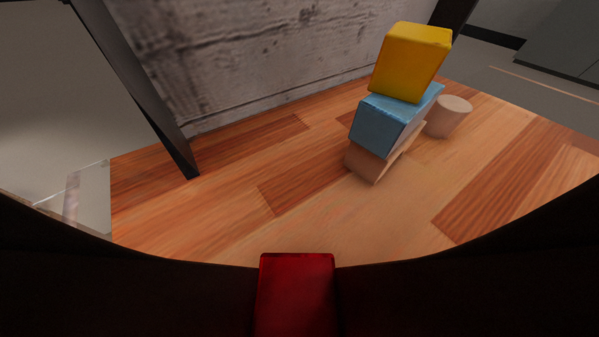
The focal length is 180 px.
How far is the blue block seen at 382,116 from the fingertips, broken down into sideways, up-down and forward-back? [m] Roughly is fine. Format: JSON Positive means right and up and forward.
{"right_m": 0.05, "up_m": 0.07, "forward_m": 0.04}
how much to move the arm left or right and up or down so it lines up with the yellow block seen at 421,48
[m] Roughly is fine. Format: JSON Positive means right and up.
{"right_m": 0.06, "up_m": 0.10}
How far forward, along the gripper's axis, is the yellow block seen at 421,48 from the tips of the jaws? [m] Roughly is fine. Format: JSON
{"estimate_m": 0.03}
